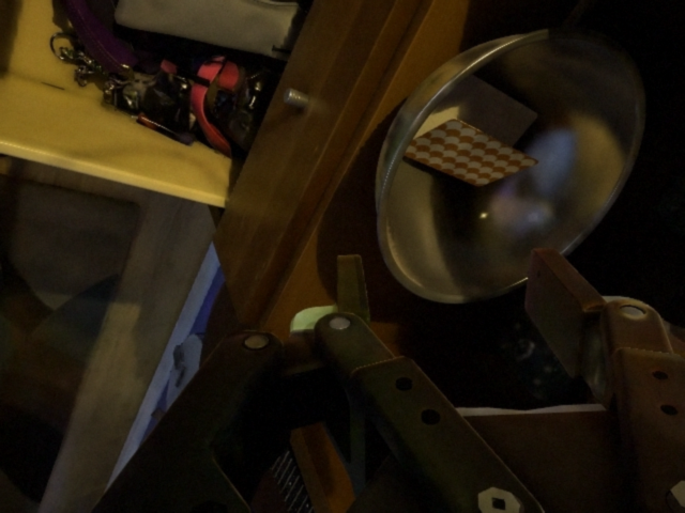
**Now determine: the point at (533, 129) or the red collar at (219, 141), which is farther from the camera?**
The red collar at (219, 141)

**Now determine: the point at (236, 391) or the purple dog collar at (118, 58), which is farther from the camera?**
The purple dog collar at (118, 58)

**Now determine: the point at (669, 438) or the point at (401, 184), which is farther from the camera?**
The point at (401, 184)

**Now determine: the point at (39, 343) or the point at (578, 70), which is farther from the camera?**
The point at (39, 343)

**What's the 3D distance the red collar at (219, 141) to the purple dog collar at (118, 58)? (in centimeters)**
12.6 centimeters

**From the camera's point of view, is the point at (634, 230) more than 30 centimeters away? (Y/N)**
Y

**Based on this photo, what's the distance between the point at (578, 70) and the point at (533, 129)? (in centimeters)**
6.0 centimeters

